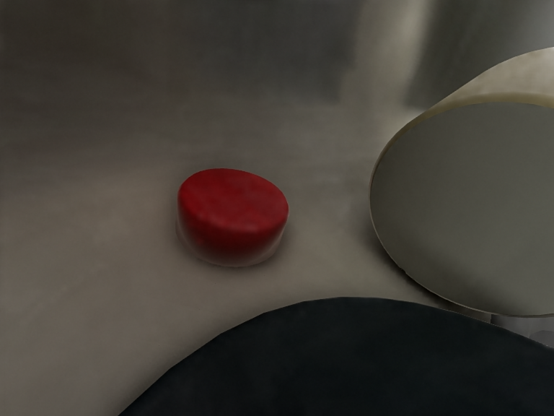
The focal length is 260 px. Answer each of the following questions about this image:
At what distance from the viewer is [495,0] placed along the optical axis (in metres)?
0.190

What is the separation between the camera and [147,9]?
85mm

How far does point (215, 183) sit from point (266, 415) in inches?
2.33

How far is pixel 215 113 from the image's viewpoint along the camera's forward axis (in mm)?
113

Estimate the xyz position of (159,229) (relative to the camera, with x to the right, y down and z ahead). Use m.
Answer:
(-0.035, 0.006, 0.078)

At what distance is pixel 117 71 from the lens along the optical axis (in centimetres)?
8.6

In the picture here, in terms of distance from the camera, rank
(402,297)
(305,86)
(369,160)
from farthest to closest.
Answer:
(369,160) > (305,86) > (402,297)

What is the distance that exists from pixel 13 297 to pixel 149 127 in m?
0.064

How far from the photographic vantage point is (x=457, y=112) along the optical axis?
0.208 ft

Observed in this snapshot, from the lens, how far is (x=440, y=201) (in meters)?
0.073

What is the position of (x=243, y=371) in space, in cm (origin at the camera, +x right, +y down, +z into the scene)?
(-0.5, 2.5, 4.1)

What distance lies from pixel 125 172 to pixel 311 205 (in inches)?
2.82

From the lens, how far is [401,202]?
8.1 cm

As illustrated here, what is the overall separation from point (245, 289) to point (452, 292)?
6.1 centimetres

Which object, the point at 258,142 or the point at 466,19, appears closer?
the point at 258,142

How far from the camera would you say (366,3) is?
0.149 metres

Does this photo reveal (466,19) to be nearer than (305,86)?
No
